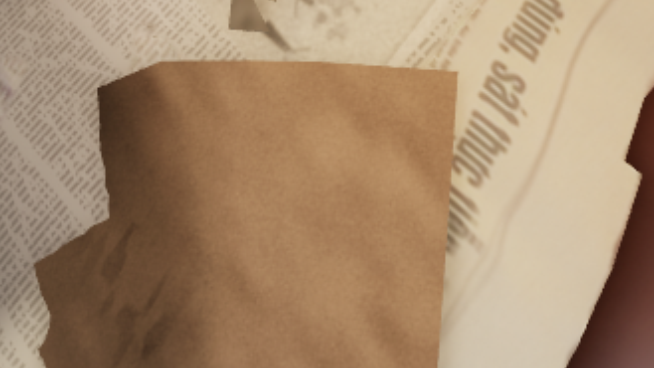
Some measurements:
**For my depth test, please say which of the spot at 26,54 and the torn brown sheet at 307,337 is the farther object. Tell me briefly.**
The more distant is the spot at 26,54.

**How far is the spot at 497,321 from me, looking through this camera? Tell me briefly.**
Close to 19.6cm.

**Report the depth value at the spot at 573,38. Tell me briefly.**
About 20.3cm from the camera.

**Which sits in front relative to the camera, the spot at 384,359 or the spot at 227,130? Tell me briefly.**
The spot at 384,359, by the look of it.

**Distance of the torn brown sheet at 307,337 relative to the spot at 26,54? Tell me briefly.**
Roughly 18.3cm.

